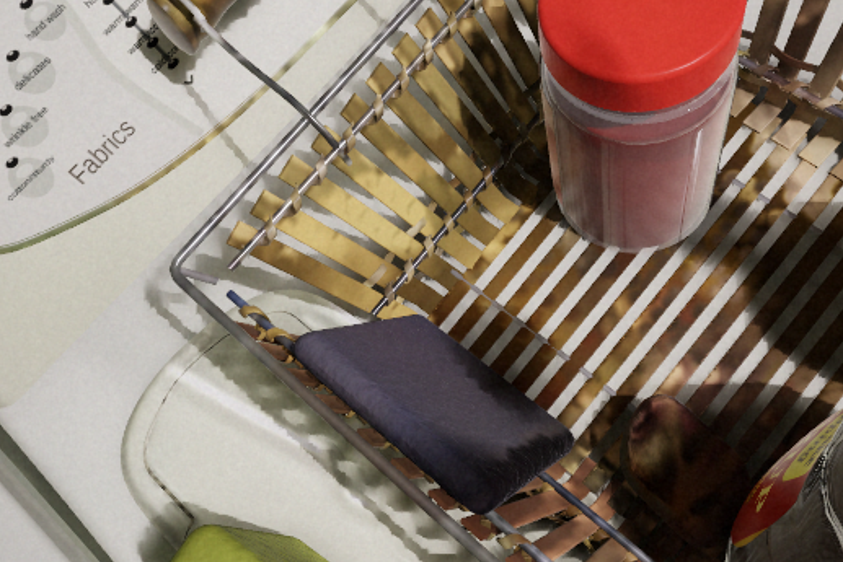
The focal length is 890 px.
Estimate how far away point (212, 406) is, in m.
0.393
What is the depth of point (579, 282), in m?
0.383
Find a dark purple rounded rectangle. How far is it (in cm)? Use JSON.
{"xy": [372, 372], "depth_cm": 30.1}
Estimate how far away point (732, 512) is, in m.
0.305
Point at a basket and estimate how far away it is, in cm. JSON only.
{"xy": [176, 4], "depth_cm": 33.4}
